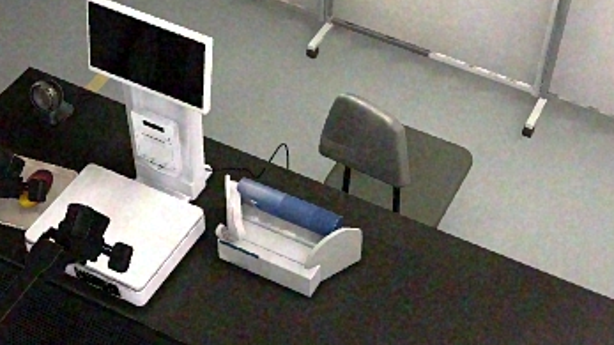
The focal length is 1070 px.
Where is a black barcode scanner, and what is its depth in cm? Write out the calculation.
Pixel: (52, 110)
Opposite edges: (33, 85), (63, 120)
Span in the image = √((63 - 33)² + (120 - 85)²) = 46 px
Physical span ≈ 13.5 cm
Distance from the camera = focal length · physical span / span in the image = 1070 · 13.5 / 46 = 314.0 cm
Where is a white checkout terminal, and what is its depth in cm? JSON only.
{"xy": [168, 64], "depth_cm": 259.6}
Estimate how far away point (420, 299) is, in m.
2.78
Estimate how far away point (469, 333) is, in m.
2.71
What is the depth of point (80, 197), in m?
2.85
